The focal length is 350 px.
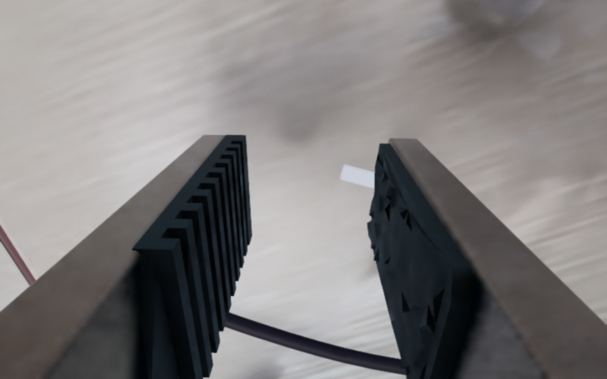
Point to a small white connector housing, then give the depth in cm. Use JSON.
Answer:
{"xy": [365, 178], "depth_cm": 11.4}

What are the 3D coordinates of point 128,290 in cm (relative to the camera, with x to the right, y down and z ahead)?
(-1.6, 0.9, 3.2)

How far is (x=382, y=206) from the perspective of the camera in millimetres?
63

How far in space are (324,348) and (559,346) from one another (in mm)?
119

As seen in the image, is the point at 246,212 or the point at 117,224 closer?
the point at 117,224

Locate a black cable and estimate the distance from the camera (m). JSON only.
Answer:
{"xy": [281, 339], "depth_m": 0.131}

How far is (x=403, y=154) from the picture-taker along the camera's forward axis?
6.1 centimetres

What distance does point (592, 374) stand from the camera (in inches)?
0.88

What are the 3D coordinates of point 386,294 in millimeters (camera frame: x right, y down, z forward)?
(14, 18, 59)

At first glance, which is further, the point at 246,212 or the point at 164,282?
the point at 246,212

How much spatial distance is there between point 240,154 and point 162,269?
0.111 ft

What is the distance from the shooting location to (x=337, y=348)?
0.133 metres

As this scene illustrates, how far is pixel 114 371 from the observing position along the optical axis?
30 mm

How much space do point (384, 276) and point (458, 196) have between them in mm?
21

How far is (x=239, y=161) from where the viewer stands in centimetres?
6.5

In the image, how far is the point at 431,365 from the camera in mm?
38

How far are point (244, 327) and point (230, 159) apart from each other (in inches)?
3.65

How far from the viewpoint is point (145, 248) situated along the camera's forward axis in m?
0.034
